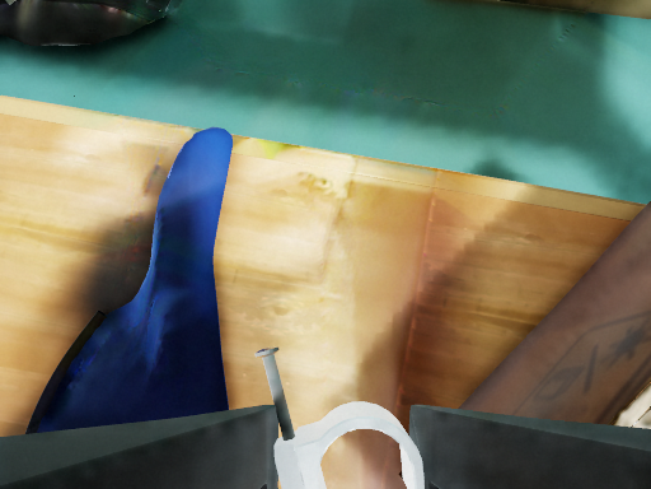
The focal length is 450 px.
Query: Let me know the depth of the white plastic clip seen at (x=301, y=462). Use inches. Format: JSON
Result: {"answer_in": 2.6}
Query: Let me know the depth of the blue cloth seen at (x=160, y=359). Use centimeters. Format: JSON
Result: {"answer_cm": 21.2}
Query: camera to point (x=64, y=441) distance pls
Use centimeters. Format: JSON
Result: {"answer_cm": 2.7}
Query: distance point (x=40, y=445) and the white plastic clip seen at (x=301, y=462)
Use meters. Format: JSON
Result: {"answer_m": 0.048}
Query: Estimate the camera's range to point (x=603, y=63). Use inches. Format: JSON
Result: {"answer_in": 15.9}
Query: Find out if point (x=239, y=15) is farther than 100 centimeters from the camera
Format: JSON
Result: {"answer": false}
